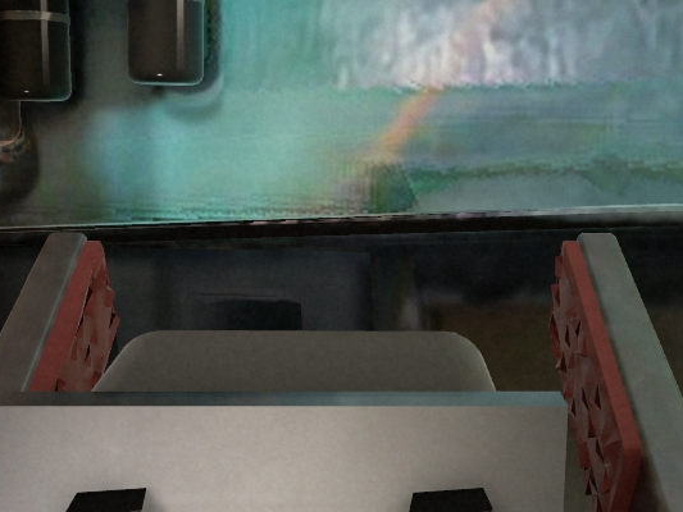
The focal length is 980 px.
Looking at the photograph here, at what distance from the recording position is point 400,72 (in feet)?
0.863

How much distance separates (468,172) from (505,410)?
21.8 cm

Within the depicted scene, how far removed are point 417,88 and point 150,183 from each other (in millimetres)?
86

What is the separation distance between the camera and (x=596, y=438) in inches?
4.68

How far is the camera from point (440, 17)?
0.258m

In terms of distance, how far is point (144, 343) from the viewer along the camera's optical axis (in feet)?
0.198

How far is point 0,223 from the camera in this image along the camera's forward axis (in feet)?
1.022

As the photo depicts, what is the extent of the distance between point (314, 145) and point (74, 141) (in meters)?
0.078

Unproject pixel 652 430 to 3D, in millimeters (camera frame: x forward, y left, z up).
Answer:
(108, -35, -19)

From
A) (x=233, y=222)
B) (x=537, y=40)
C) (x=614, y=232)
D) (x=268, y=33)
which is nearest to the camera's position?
(x=614, y=232)

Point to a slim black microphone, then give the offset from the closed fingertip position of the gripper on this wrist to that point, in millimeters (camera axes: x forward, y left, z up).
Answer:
[36, 54], offset (134, 85, 61)

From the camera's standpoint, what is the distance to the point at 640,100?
0.800 feet

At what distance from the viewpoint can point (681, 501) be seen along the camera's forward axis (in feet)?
0.329

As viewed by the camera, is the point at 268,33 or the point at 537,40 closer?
the point at 537,40

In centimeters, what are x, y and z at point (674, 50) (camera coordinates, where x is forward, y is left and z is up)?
(24.0, -8.2, 5.1)

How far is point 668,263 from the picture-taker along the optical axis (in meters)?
0.233

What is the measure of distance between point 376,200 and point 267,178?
33mm
